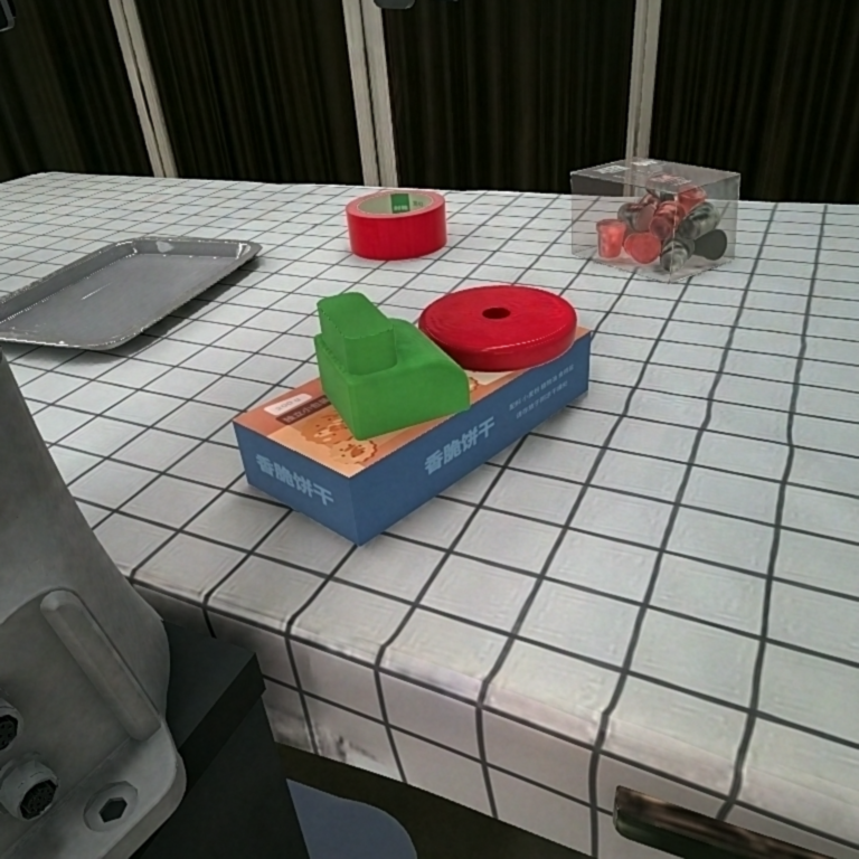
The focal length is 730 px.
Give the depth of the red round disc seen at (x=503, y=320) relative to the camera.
44.2 centimeters
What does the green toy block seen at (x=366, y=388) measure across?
6.6 centimeters
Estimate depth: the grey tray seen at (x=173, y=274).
73.6 centimeters
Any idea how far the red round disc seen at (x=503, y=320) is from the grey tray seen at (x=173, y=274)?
43.1 centimeters
